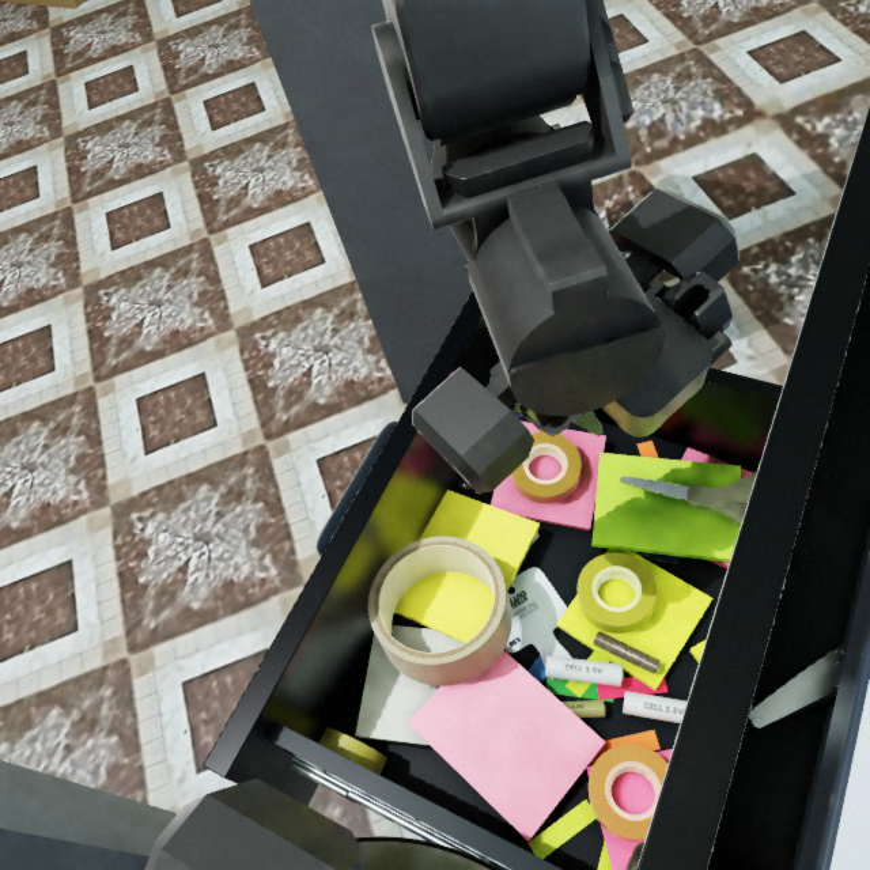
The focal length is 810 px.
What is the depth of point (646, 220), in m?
0.422
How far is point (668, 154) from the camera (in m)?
1.092
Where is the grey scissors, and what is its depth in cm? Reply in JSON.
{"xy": [708, 499], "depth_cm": 56.9}
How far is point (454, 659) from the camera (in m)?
0.494
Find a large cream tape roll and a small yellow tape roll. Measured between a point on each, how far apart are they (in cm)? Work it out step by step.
Large cream tape roll: at (494, 638), depth ≈ 50.5 cm
Small yellow tape roll: at (640, 579), depth ≈ 54.6 cm
Difference across the image ≈ 10.7 cm
Depth difference = 54.6 - 50.5 = 4.1 cm
Straight-line distance = √(difference across the image² + depth difference²) = √(10.7² + 4.1²) = 11.5 cm
